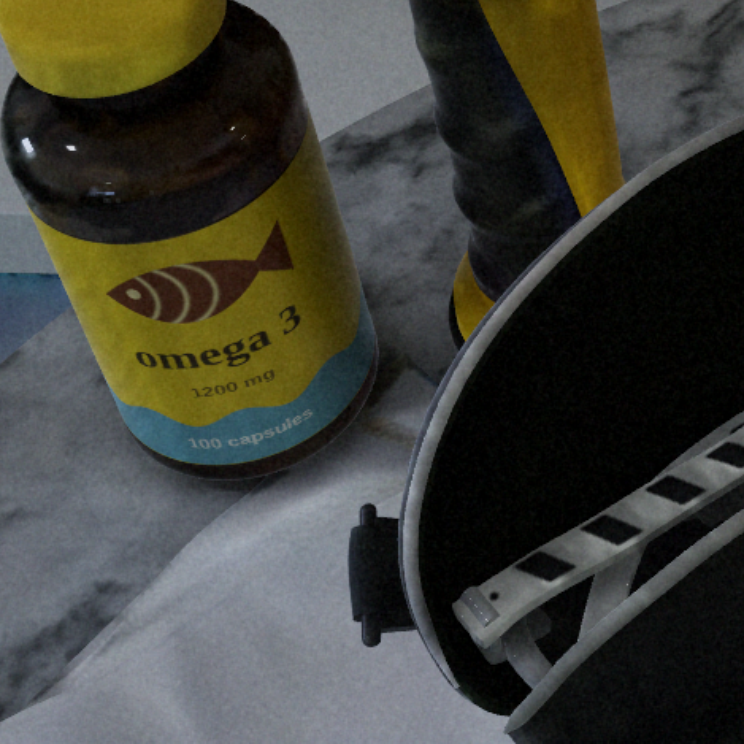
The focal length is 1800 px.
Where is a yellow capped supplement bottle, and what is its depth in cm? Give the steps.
Pixel: (197, 253)
Endpoints: (69, 298), (337, 205)
Apparent size = √((337 − 69)² + (298 − 205)²) = 284 px
True size ≈ 7.8 cm
Depth = focal length × true size ÷ apparent size = 1800 × 7.8 ÷ 284 = 49.4 cm
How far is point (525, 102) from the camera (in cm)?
43.0
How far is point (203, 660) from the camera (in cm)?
49.6
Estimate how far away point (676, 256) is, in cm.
34.5
